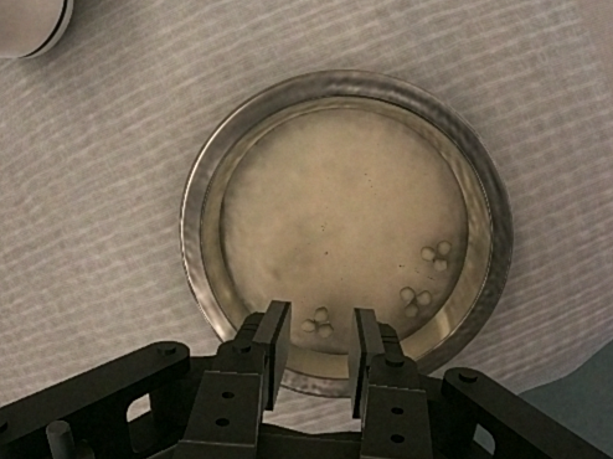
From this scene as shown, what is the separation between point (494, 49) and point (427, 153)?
0.068 metres

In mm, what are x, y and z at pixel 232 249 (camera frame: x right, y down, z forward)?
(-32, 9, 195)

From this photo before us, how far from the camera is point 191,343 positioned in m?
0.232

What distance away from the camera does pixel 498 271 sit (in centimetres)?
17.2

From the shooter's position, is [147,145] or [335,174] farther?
[147,145]

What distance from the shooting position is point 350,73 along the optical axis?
0.533 feet

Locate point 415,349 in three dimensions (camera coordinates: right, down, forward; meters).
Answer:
(0.047, 0.052, 0.188)

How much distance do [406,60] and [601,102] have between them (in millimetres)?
104

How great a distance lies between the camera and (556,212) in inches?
8.03

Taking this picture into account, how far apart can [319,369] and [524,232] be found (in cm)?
12.0

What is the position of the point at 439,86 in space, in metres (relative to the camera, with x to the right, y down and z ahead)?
(0.061, -0.068, 0.198)

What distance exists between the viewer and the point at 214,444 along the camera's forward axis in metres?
0.063

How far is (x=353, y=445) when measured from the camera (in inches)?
3.04

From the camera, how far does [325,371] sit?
19.1cm

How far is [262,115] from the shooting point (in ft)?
0.553

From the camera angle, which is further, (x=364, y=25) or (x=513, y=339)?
(x=513, y=339)

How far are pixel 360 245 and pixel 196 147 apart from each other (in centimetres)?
9.2

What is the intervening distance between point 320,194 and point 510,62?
11.3 cm

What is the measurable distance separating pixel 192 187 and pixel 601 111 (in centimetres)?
20.0

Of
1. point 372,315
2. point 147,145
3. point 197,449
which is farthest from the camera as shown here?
point 147,145

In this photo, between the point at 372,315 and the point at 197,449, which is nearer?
the point at 197,449

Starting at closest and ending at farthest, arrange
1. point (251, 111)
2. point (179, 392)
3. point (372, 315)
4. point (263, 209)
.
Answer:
point (179, 392), point (372, 315), point (251, 111), point (263, 209)

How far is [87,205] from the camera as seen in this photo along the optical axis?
0.728 feet
